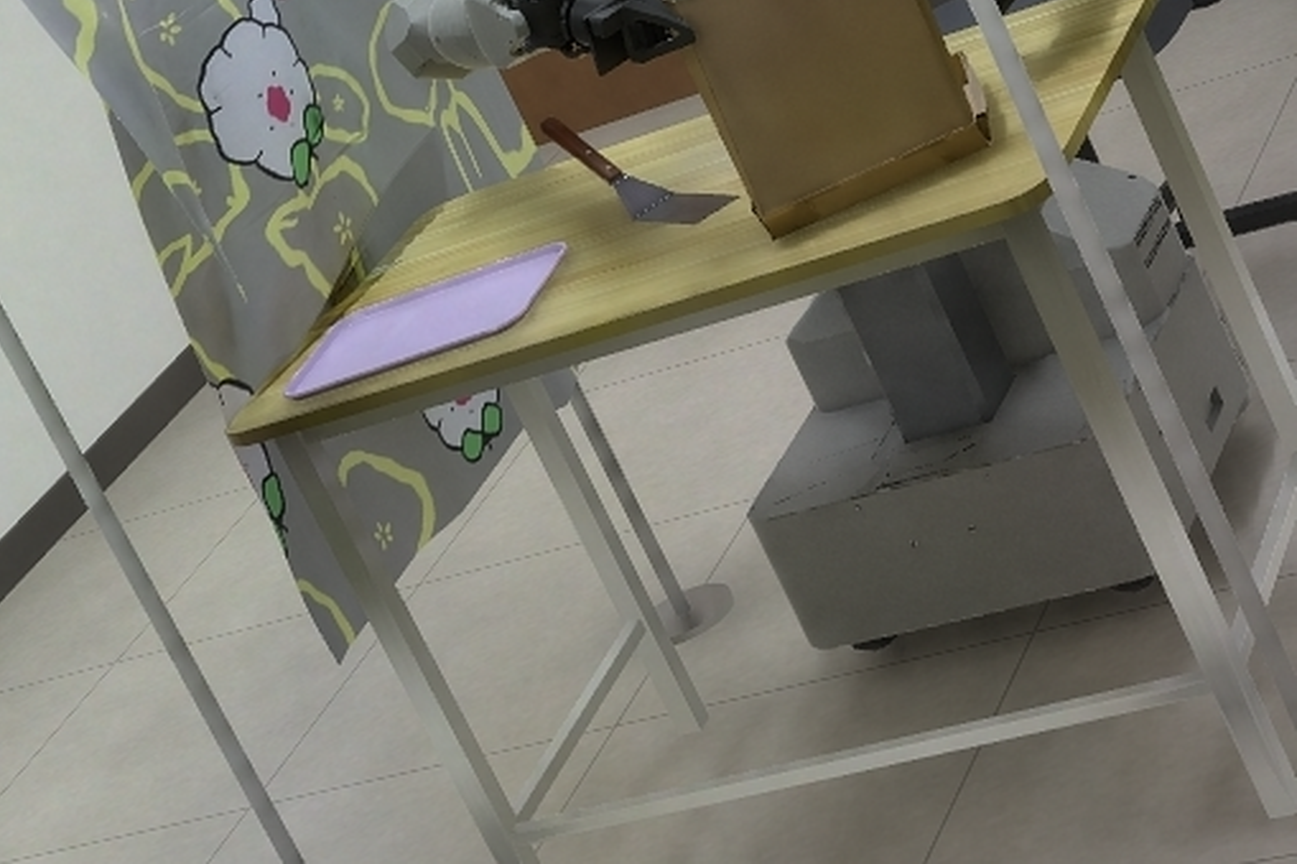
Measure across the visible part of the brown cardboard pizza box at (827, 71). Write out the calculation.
Real size ≈ 24.2 cm
Opposite edges: (714, 121), (937, 24)
Size in pixels = √((937 − 714)² + (121 − 24)²) = 243 px
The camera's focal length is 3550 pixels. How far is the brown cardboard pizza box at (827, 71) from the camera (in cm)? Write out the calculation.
Depth = focal length × real size ÷ size in pixels = 3550 × 24.2 ÷ 243 = 353.5 cm
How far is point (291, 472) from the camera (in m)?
3.894
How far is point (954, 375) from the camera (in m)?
4.259
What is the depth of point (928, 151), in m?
3.538
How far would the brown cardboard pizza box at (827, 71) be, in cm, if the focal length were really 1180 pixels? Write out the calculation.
Depth = focal length × real size ÷ size in pixels = 1180 × 24.2 ÷ 243 = 117.5 cm
